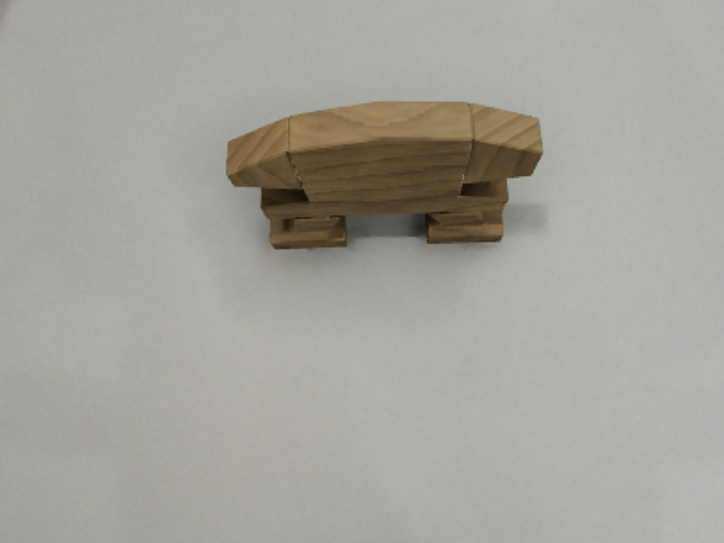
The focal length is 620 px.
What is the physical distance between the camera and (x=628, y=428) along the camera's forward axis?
0.113 meters

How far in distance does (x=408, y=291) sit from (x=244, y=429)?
4.3cm

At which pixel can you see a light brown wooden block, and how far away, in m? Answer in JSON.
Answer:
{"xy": [317, 157], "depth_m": 0.088}

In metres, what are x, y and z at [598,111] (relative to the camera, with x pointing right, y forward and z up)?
(0.053, 0.129, 0.036)

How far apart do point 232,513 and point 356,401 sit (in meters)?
0.034

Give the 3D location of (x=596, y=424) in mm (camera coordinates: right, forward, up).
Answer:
(46, 114, -30)

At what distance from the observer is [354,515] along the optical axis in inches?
4.44

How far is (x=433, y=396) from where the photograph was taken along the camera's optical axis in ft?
0.385

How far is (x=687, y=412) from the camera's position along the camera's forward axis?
0.369 feet

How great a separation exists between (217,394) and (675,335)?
0.094 metres

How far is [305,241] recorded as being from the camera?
0.395ft

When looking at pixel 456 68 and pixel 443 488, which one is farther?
pixel 456 68

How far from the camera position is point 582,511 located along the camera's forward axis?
0.360 ft

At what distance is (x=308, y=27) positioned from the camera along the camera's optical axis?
139 millimetres

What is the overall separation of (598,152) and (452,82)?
0.036 metres

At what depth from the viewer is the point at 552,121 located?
12.9 centimetres
